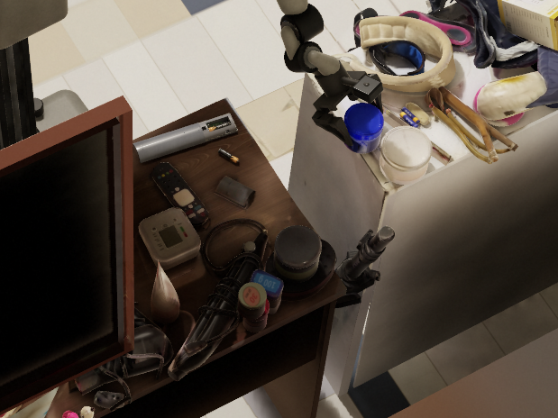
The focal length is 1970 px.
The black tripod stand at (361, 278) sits 3.87 m from the camera.
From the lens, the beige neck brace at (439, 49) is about 3.83 m away.
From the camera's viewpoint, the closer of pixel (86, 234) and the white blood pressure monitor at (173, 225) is pixel (86, 234).
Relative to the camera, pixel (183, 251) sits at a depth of 3.69 m.
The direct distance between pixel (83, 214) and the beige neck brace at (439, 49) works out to 1.10 m.
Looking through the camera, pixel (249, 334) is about 3.66 m away.
